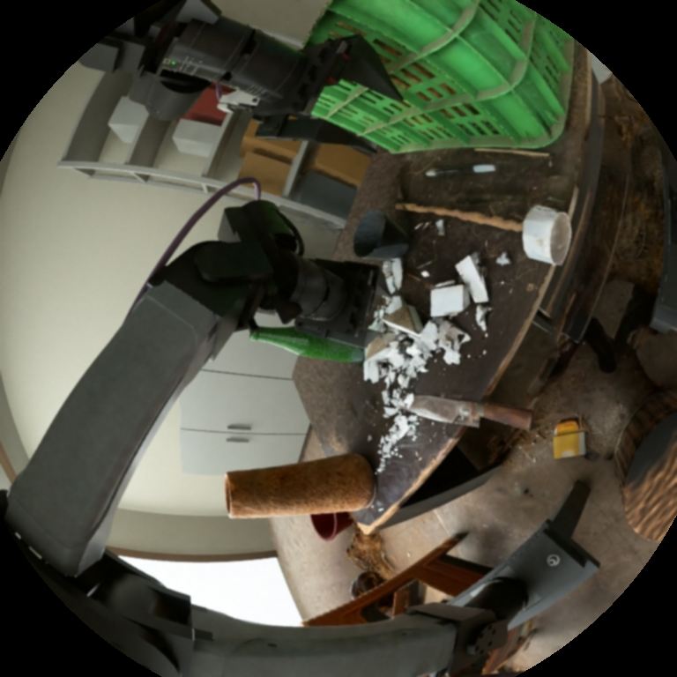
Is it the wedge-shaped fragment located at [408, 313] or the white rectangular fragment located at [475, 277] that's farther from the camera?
wedge-shaped fragment
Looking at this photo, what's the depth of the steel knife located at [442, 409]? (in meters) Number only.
0.334
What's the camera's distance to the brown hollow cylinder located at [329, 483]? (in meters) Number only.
0.389
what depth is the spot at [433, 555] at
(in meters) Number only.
0.548
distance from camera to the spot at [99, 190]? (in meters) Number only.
0.944
